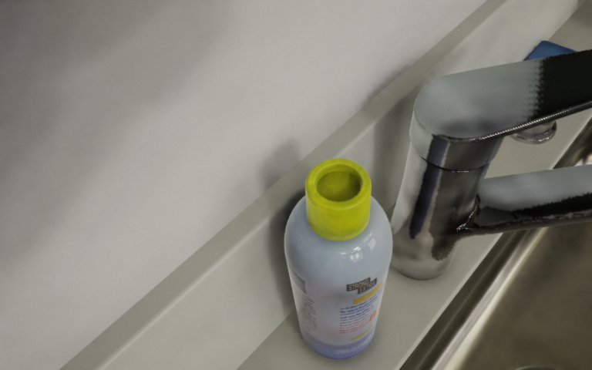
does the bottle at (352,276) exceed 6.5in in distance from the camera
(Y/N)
Y
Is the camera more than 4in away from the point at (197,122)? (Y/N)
Y
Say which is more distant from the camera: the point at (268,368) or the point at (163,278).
Of the point at (268,368) and the point at (163,278), the more distant from the viewpoint is the point at (268,368).
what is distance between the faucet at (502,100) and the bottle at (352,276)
The bottle at (352,276) lies at a distance from the faucet at (502,100) of about 5.3in.
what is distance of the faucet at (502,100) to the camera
Seen from the camera, the faucet at (502,100) lies at a depth of 9.6in.
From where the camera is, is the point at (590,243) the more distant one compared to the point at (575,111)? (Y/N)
Y
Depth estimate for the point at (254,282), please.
The camera's distance to the point at (254,282) comes out to 11.0in.
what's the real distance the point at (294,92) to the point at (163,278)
As the crow flies, the point at (294,92) to the point at (163,278) is 4.8in.
